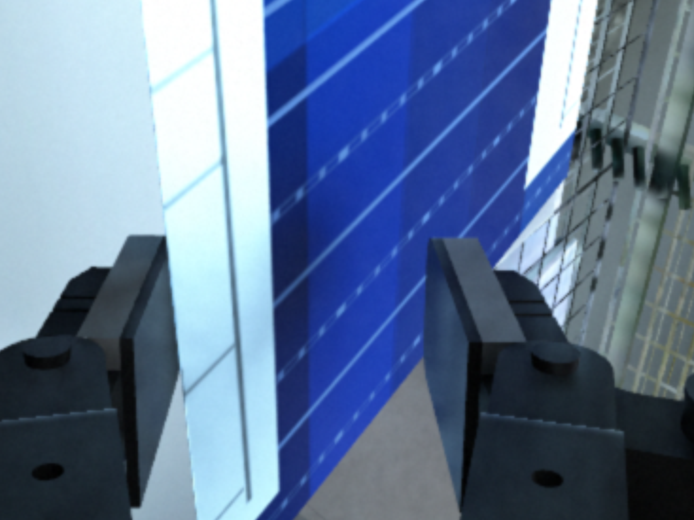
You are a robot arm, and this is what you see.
- Measure how much further back pixel (265, 55) is relative to pixel (485, 519).
- 6.0 centimetres
- Could you estimate how far pixel (16, 405) is from the camera?
- 10.7 centimetres
- Find the distance between pixel (452, 199) and the camera.
- 22.8 centimetres
- Depth estimate for pixel (174, 250), please.
- 14.2 centimetres
